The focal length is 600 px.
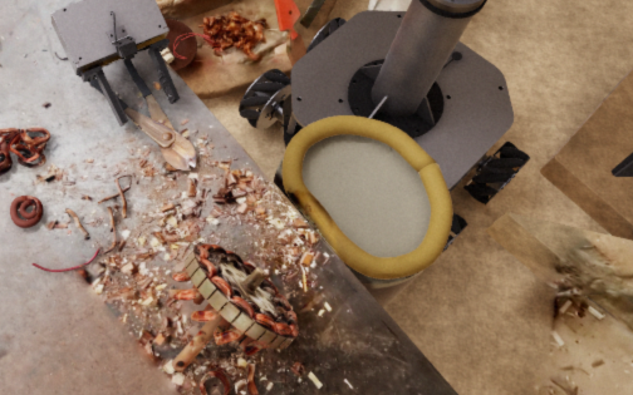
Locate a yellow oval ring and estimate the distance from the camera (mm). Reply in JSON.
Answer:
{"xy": [353, 126], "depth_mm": 1261}

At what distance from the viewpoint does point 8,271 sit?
2.334 feet

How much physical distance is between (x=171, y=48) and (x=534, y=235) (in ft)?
3.857

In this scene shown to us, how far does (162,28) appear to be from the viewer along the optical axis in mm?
818

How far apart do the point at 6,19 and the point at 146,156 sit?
34.5 cm

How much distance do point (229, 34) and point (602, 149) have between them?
3.856 feet

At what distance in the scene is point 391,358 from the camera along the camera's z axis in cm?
76.3

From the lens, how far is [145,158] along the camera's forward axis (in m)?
0.820

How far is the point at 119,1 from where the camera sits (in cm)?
79.4

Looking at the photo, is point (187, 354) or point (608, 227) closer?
point (187, 354)

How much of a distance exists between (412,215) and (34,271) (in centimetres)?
75.1

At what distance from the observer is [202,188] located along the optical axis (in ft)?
2.678

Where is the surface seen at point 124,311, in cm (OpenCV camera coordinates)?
(-24.2, 14.4, 72.0)

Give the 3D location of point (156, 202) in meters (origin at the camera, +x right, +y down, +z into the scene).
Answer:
(-0.221, 0.007, 0.794)

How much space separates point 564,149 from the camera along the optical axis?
1.969 m

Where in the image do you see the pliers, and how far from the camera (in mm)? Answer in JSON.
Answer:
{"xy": [165, 137], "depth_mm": 822}

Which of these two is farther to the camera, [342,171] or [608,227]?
[608,227]

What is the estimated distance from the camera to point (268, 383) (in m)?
0.719
